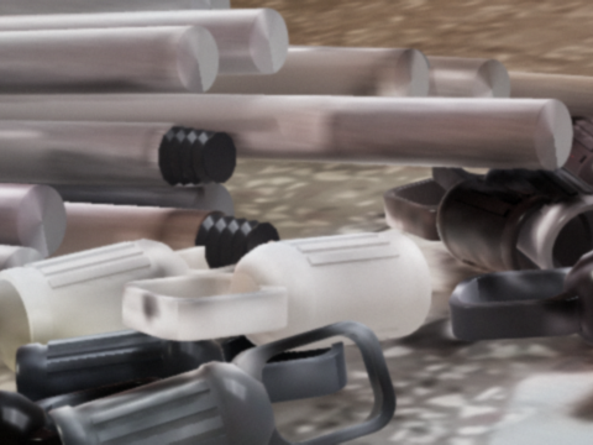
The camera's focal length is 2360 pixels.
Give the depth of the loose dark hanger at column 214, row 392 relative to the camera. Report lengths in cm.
It's about 55.4 cm away.
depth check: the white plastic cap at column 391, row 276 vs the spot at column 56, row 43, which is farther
The spot at column 56, row 43, I'd say.
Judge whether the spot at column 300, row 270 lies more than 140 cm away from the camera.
No
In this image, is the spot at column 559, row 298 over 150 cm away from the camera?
No
